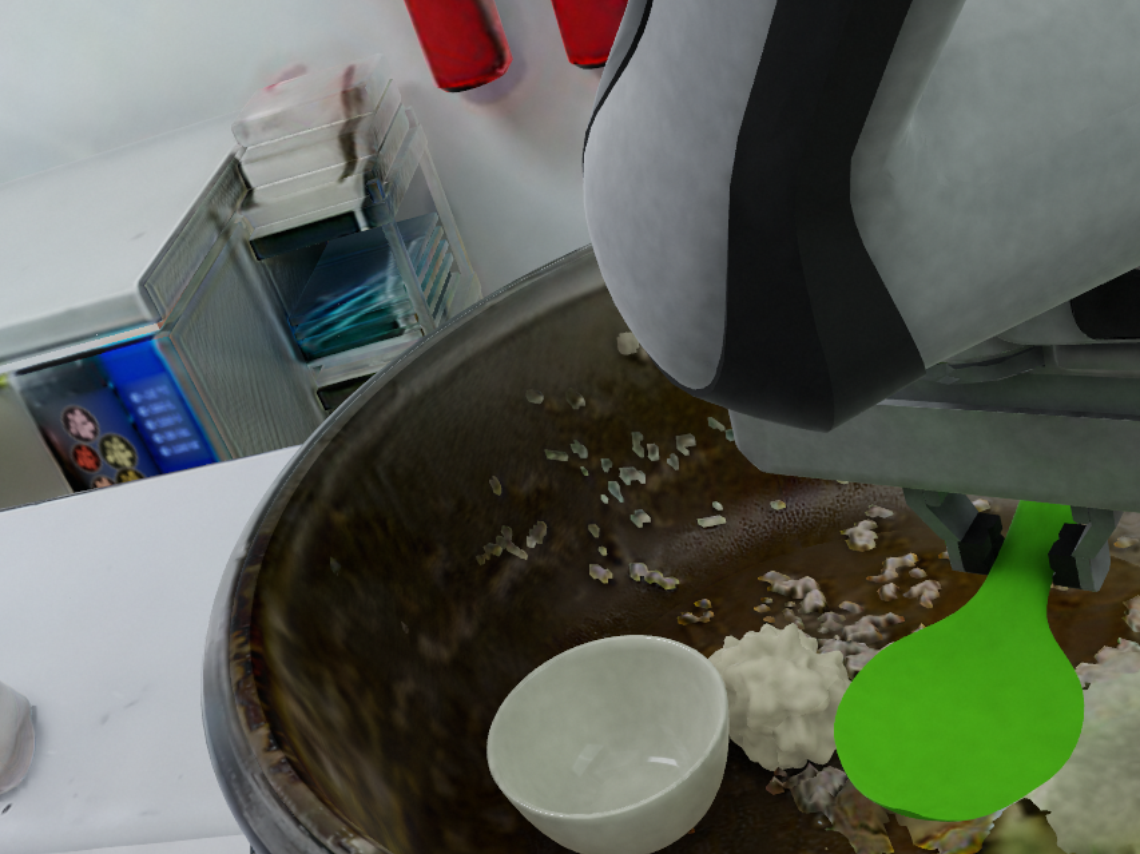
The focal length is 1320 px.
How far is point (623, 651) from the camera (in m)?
0.626
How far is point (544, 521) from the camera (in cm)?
71.5
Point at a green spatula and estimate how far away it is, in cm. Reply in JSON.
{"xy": [965, 684], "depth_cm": 45.4}
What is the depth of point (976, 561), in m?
0.491
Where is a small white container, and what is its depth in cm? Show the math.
Position in the image: (587, 762)
Edges: (486, 747), (728, 747)
Size in the image = 728 - 486 = 242 px
Physical size ≈ 10.9 cm
Depth = focal length * physical size / size in the image = 1320 * 10.9 / 242 = 59.5 cm
